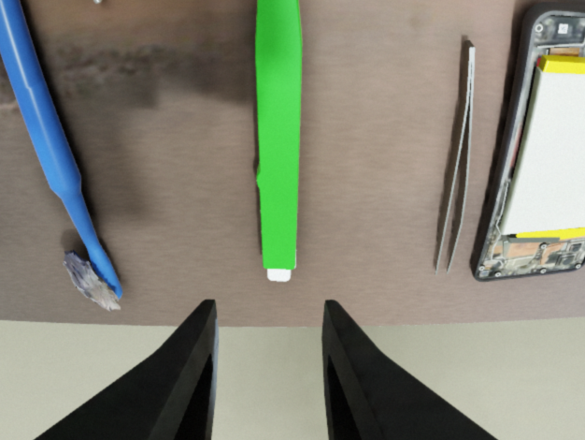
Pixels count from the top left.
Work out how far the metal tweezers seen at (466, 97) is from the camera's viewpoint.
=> It's roughly 6.5 inches from the lens.
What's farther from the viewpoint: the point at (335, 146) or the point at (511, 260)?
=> The point at (511, 260) sits farther back.
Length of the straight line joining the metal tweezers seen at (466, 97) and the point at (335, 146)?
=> Around 2.3 inches.
